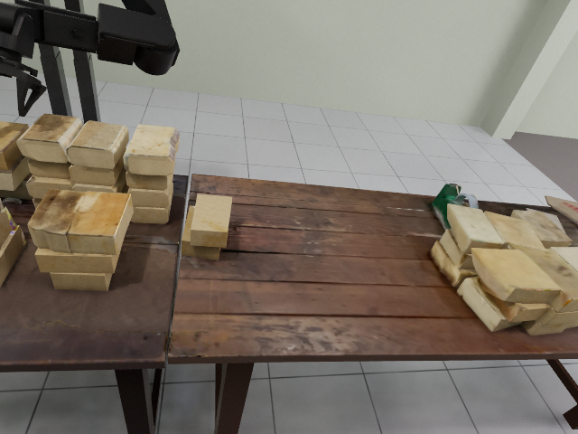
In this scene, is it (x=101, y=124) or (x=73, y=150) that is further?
(x=101, y=124)

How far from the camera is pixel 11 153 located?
84.7 cm

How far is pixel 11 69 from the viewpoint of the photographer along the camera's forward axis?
0.726 metres

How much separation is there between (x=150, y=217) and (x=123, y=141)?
0.628 feet

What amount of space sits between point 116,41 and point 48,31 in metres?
0.134

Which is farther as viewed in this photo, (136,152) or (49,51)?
(49,51)

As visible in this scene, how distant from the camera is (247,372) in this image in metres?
0.853

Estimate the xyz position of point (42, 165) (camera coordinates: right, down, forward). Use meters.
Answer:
(-0.551, -0.116, 0.828)

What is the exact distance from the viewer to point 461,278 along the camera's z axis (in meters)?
0.938

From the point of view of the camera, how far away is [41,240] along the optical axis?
0.677 metres

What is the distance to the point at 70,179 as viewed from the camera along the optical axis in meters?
0.860

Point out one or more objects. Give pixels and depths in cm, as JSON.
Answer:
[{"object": "orange stained block", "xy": [88, 227], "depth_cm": 68.6}, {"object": "beige bevelled block", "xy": [105, 143], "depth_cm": 82.4}, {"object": "rectangular block", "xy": [211, 223], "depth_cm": 83.0}, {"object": "pale bevelled block", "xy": [147, 156], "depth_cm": 82.0}, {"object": "dark stained block", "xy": [60, 204], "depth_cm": 71.9}]

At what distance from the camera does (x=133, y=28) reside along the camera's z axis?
84.4 centimetres

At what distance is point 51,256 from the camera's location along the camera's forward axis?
0.685 metres

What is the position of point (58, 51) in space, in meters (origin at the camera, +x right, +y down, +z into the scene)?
(-0.769, -0.549, 1.231)

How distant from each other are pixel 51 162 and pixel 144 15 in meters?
0.400

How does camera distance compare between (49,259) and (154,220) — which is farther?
(154,220)

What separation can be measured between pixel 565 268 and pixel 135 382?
40.41 inches
